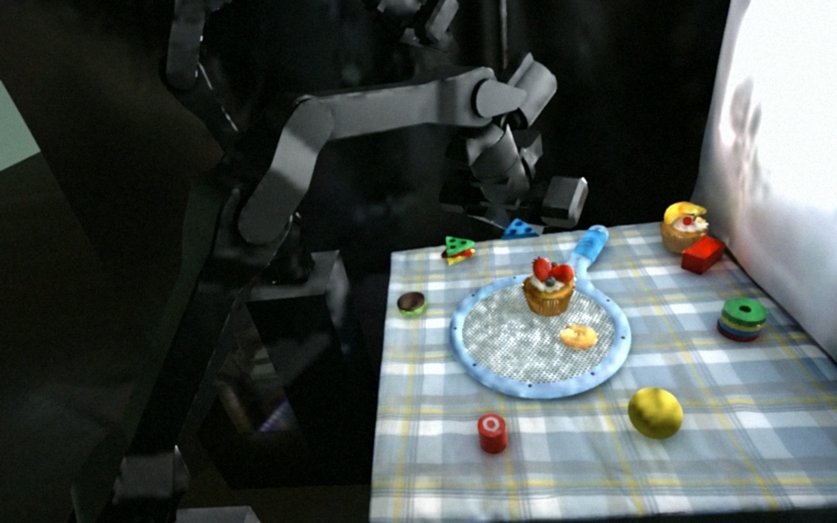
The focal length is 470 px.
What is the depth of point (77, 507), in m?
0.367
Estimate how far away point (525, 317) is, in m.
0.641
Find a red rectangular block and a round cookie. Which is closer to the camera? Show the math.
Red rectangular block: at (713, 248), depth ≈ 67.8 cm
Round cookie: at (588, 338), depth ≈ 57.7 cm
Compare the depths: 57.7 < 67.8
Closer to the camera: round cookie
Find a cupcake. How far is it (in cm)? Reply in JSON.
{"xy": [681, 228], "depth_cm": 70.5}
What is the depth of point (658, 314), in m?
0.623
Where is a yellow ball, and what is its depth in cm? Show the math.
Position in the image: (653, 409)
Endpoints: (637, 431), (672, 396)
Apparent span = √((672 − 637)² + (431 − 396)²) = 49 px
True span ≈ 4.9 cm
Depth = focal length × true span ÷ apparent span = 470 × 4.9 ÷ 49 = 47.0 cm
